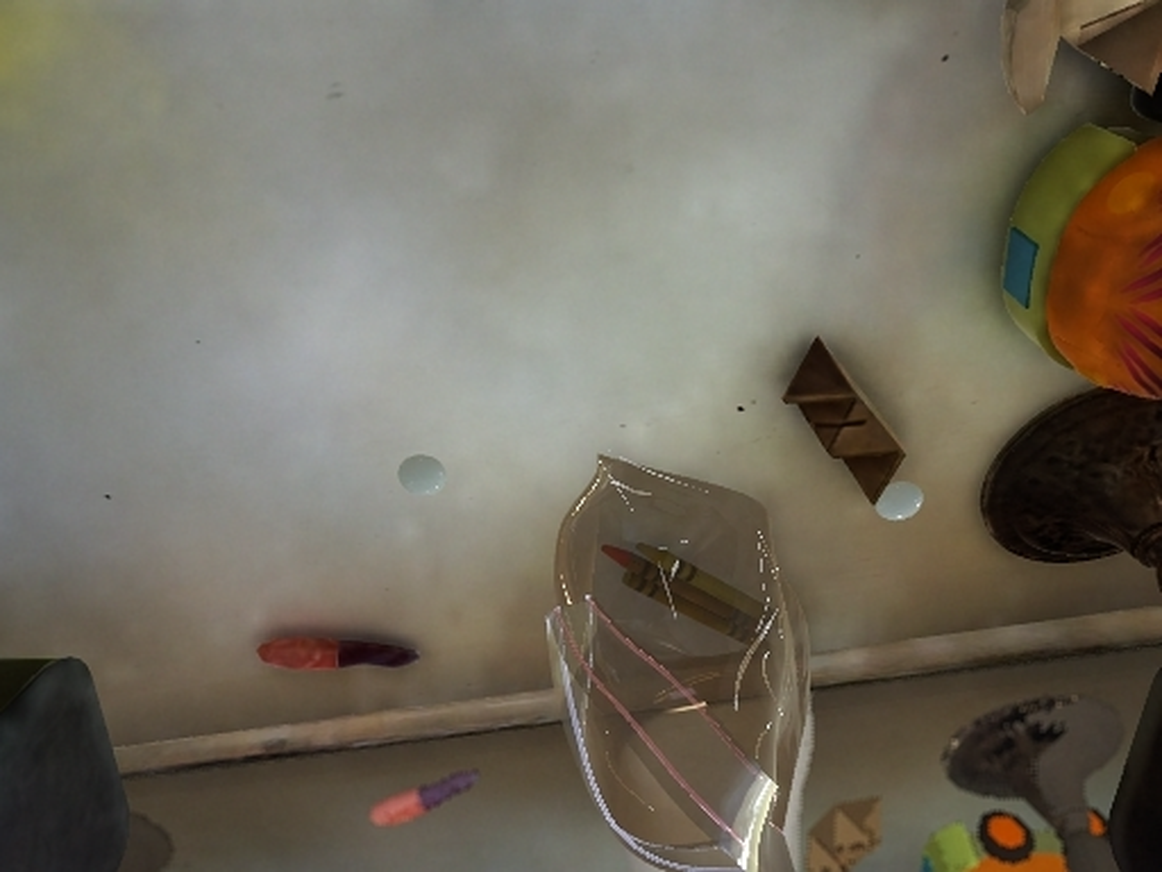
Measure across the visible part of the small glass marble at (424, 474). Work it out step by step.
True size ≈ 1.9 cm
Edge pixels: (397, 474), (447, 474)
Apparent size = 447 - 397 = 50 px
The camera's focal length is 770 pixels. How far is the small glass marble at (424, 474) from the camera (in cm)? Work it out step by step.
Depth = focal length × true size / apparent size = 770 × 1.9 / 50 = 29.3 cm
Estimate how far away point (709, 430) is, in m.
0.30
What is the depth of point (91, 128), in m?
0.23
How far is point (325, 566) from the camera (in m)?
0.34
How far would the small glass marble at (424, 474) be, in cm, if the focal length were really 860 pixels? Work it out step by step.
Depth = focal length × true size / apparent size = 860 × 1.9 / 50 = 32.7 cm
